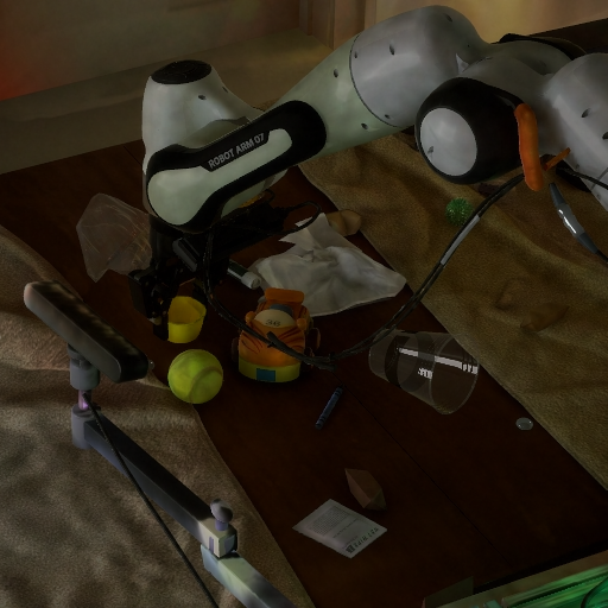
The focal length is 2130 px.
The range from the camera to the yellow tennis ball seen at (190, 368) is 2.5 meters.
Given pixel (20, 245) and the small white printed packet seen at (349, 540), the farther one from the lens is pixel (20, 245).
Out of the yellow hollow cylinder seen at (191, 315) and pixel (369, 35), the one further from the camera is the yellow hollow cylinder seen at (191, 315).
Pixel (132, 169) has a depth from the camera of 2.9 meters.
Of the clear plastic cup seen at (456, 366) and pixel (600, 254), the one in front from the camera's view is pixel (600, 254).
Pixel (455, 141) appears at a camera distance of 2.0 meters.
